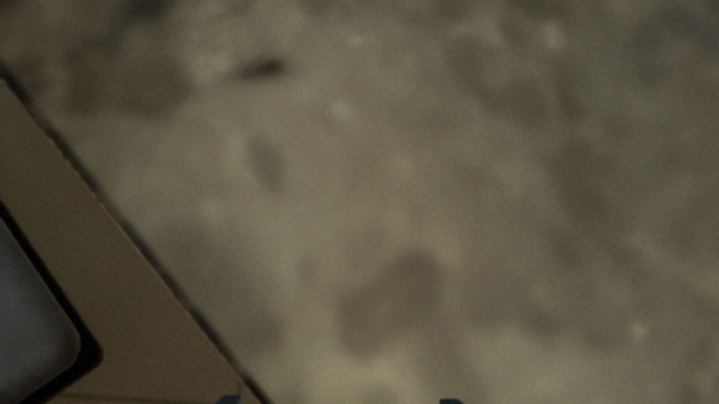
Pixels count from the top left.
### Compute the depth of the surface at (54, 339) in camera coordinates. Report lengths in centimeters. Answer in a sentence.
The surface at (54, 339) lies at roughly 100.0 cm from the camera.

### Compute the depth of the surface at (36, 350) in camera coordinates. Report lengths in centimeters. Answer in a sentence.
The surface at (36, 350) lies at roughly 98.9 cm from the camera.

### Compute the depth of the surface at (88, 352) in camera coordinates. Report lengths in centimeters. Answer in a sentence.
The surface at (88, 352) lies at roughly 107.9 cm from the camera.

### Compute the depth of the surface at (27, 311) in camera coordinates. Report lengths in centimeters. Answer in a sentence.
The surface at (27, 311) lies at roughly 100.2 cm from the camera.

### Compute the depth of the surface at (0, 351) in camera coordinates. Report lengths in centimeters. Answer in a sentence.
The surface at (0, 351) lies at roughly 98.3 cm from the camera.

### Compute the depth of the surface at (237, 401) in camera coordinates. Report lengths in centimeters. Answer in a sentence.
The surface at (237, 401) lies at roughly 10.6 cm from the camera.

### How far away from the viewer does the surface at (452, 403) sit in centimeters? Answer in a sentence.
Along the camera's viewing axis, the surface at (452, 403) is 10.8 cm out.

